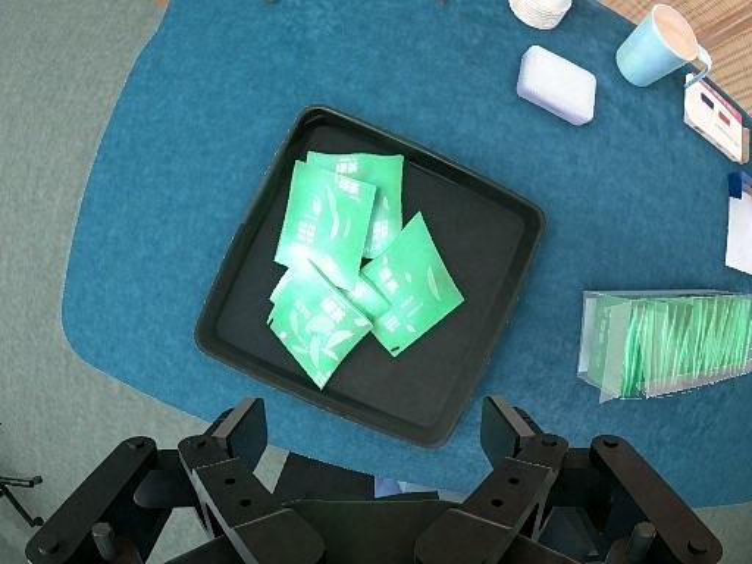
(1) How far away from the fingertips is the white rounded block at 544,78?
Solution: 386 millimeters from the fingertips.
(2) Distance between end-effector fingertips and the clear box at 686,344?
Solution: 340 millimeters, roughly.
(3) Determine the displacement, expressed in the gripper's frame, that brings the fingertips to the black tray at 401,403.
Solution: In the end effector's own frame, reaching the black tray at 401,403 takes a move of 29 millimeters right, 98 millimeters down and 241 millimeters forward.
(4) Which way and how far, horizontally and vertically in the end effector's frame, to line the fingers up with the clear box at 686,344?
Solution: Aligning the claw with the clear box at 686,344 in the tool frame takes 310 millimeters right and 20 millimeters down.
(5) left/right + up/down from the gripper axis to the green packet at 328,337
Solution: To center the green packet at 328,337 on the tool axis, the gripper moves 46 millimeters left and 21 millimeters down.
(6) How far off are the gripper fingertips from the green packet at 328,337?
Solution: The fingertips are 231 millimeters from the green packet at 328,337.
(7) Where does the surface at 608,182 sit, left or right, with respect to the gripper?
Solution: My answer: right.
